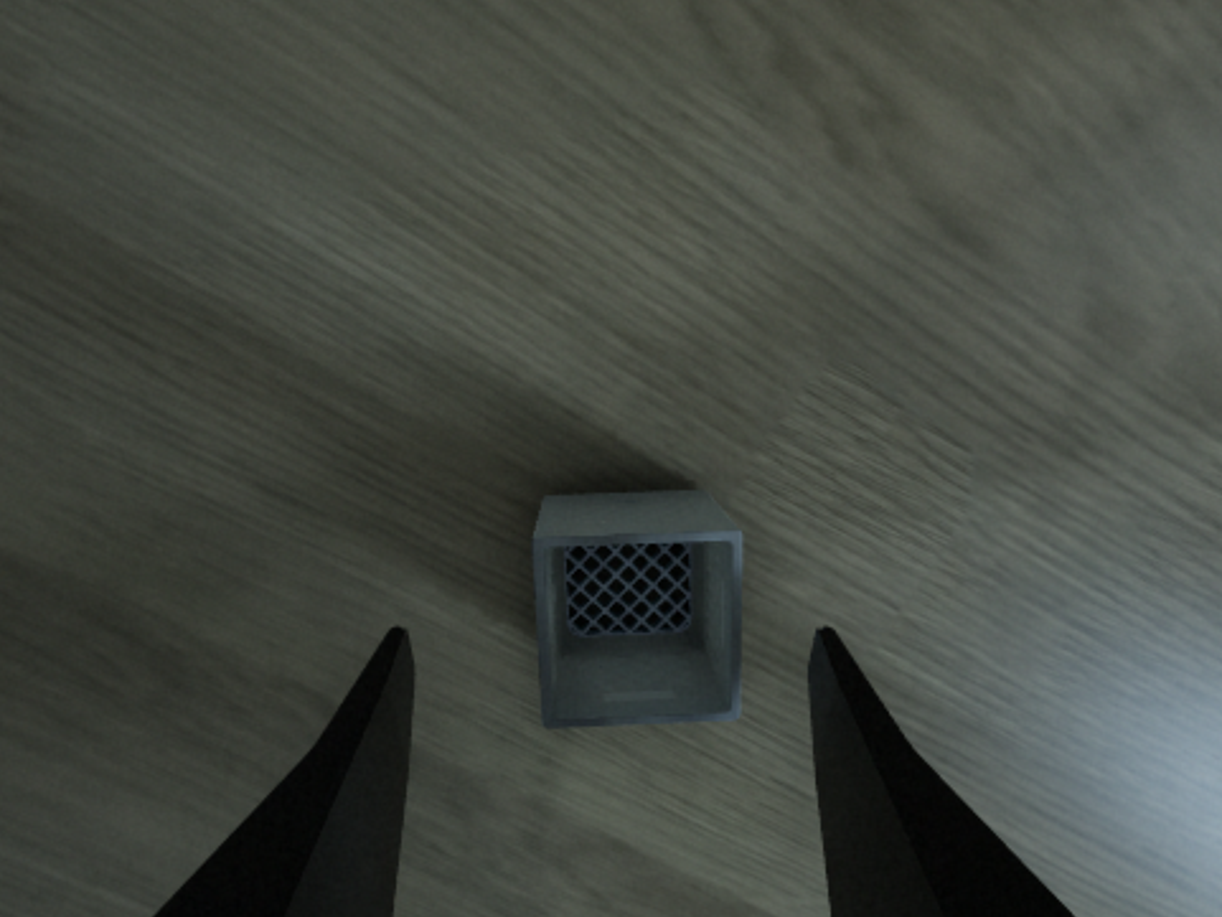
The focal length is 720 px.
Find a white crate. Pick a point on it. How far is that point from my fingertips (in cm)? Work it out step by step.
Where the fingertips would meet: at (611, 653), depth: about 13.3 cm
White crate: at (577, 664), depth: about 16.4 cm
Ahead = object depth - fingertip depth = 16.4 - 13.3 = 3.1 cm
Right of the fingertips: about -0.7 cm
Down from the fingertips: about 0.9 cm
Straight-line distance = sqrt(ahead^2 + right^2 + down^2) = sqrt(3.1^2 + (-0.7)^2 + 0.9^2) = 3.3 cm
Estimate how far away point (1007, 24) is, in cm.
14.9
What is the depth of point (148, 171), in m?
0.15
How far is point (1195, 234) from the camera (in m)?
0.16
